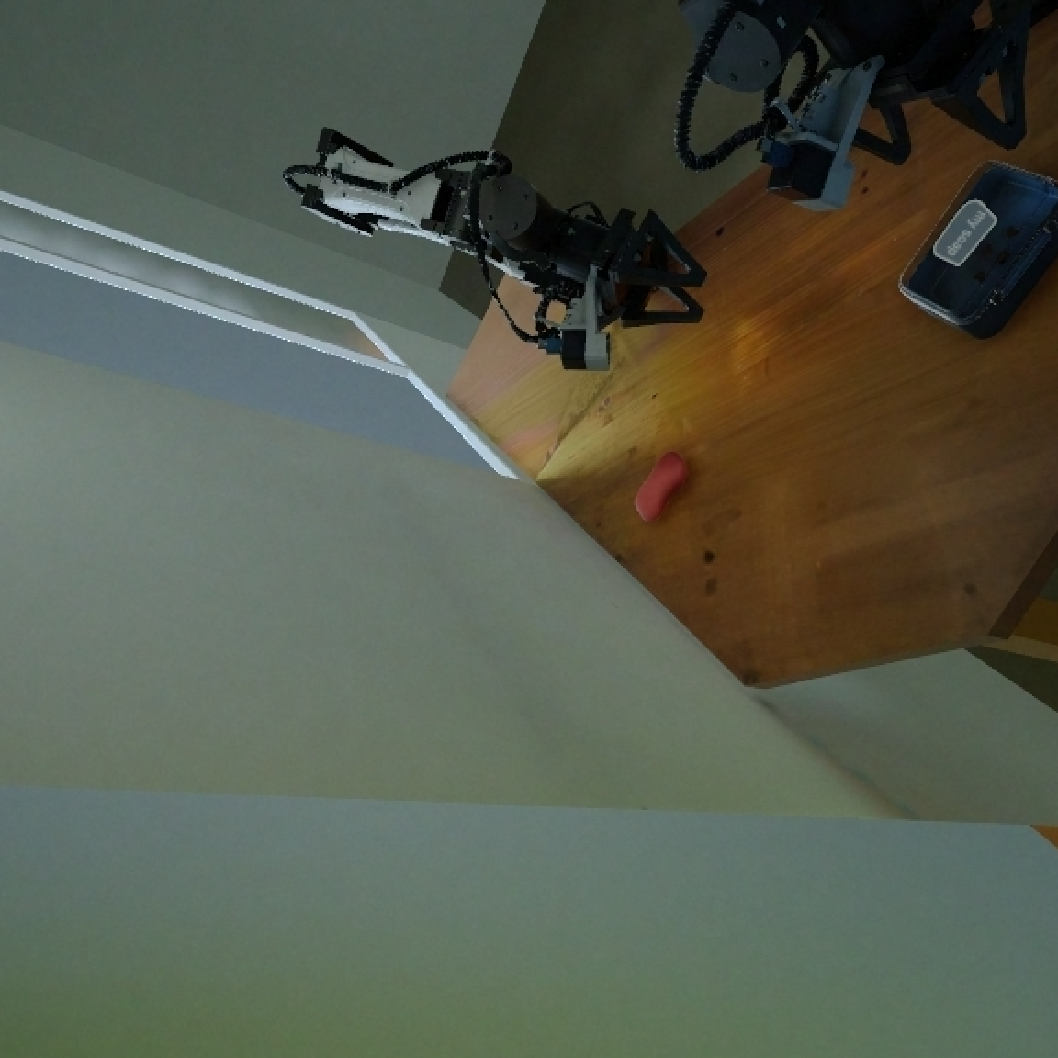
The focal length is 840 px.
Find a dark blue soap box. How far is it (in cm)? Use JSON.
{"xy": [996, 254], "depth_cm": 66.1}
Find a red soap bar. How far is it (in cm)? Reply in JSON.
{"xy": [652, 502], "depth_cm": 100.0}
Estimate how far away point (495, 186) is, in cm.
76.5
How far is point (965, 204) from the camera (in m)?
0.693
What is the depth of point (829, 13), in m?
0.527
